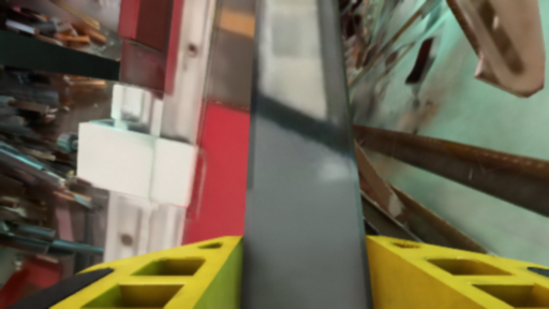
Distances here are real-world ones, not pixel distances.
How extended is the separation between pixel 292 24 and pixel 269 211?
75 mm

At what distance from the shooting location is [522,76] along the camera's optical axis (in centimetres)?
16.8

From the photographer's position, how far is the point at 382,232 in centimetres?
41.3

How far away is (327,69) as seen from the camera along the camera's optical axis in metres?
0.093

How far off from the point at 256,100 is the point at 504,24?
18.4cm

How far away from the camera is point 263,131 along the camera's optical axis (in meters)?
0.084

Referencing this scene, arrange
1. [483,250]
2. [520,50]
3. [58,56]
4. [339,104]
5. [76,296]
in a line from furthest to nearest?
[58,56] > [483,250] > [520,50] > [339,104] > [76,296]

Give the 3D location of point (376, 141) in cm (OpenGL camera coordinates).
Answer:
(22.1, 2.9, -54.3)

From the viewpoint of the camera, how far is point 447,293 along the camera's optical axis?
0.132 feet

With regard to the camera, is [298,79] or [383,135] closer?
[298,79]

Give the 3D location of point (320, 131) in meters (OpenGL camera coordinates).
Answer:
(0.015, 0.008, -0.084)

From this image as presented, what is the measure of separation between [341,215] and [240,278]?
1.33 inches

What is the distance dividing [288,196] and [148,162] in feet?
0.515

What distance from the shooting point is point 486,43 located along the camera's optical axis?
166 millimetres

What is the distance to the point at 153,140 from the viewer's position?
0.191m

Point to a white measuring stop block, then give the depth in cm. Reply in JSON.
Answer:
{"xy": [131, 152], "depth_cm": 19.4}

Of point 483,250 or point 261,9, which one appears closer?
point 261,9

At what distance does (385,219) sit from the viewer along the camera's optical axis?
44.3 cm
